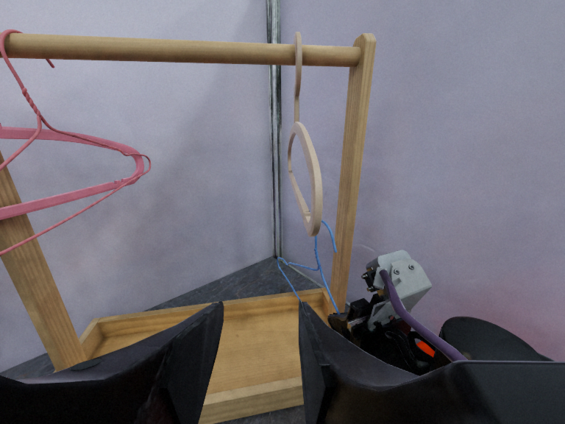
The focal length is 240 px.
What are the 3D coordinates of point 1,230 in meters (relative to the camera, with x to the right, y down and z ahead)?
(-0.383, 0.025, 0.321)

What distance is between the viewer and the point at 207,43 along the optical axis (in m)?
0.299

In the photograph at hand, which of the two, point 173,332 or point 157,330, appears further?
point 157,330

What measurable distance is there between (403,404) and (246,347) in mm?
581

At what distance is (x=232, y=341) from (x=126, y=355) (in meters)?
0.548

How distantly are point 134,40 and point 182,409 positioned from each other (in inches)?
14.71

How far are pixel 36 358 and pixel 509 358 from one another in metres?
0.800

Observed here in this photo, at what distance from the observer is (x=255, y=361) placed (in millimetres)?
493

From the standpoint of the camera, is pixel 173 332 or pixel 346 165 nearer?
pixel 173 332

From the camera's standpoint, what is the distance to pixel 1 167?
0.846 feet

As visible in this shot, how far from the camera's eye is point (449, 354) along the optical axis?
0.432 feet

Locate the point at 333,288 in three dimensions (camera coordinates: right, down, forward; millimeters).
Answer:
(108, 162, 498)

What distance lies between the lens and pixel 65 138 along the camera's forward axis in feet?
1.214

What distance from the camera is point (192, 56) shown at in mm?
301

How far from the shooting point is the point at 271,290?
710 millimetres

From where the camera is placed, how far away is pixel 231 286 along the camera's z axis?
2.392 feet

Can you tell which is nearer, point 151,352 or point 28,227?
point 151,352

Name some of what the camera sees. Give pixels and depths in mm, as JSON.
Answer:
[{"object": "thick pink hanger", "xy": [64, 199], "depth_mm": 376}, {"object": "thin blue hanger", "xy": [318, 264], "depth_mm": 389}, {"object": "thin pink hanger", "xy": [28, 143], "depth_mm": 285}, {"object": "beige hanger", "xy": [308, 148], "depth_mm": 219}]
